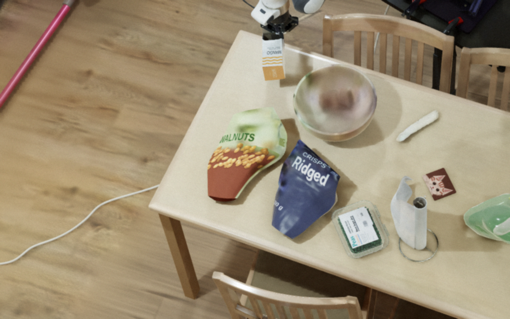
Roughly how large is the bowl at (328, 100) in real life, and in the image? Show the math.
Physical span ≈ 27.7 cm
Edge pixels: (292, 102), (376, 102)
Apparent span = 376 - 292 = 84 px
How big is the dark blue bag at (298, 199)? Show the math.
Physical span ≈ 27.5 cm
Edge pixels: (278, 230), (324, 161)
Apparent span = sqrt((324 - 278)^2 + (230 - 161)^2) = 83 px
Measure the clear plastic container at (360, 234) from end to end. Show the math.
Physical span ≈ 14.4 cm
Edge pixels: (339, 238), (380, 220)
Apparent span = sqrt((380 - 339)^2 + (238 - 220)^2) = 45 px
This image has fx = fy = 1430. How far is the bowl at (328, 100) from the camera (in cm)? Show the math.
Depth = focal length * physical span / apparent span = 1430 * 27.7 / 84 = 471.6 cm
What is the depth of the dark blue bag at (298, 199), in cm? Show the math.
Depth = focal length * physical span / apparent span = 1430 * 27.5 / 83 = 473.8 cm
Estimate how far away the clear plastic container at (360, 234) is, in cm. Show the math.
Depth = focal length * physical span / apparent span = 1430 * 14.4 / 45 = 457.6 cm
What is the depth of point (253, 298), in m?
4.541
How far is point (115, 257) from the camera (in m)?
5.521
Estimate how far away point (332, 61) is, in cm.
497.3
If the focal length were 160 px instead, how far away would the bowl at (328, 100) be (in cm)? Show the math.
Depth = focal length * physical span / apparent span = 160 * 27.7 / 84 = 52.8 cm
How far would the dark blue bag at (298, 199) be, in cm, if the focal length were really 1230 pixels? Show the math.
Depth = focal length * physical span / apparent span = 1230 * 27.5 / 83 = 407.5 cm
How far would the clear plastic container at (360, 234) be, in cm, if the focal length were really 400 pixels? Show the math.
Depth = focal length * physical span / apparent span = 400 * 14.4 / 45 = 128.0 cm
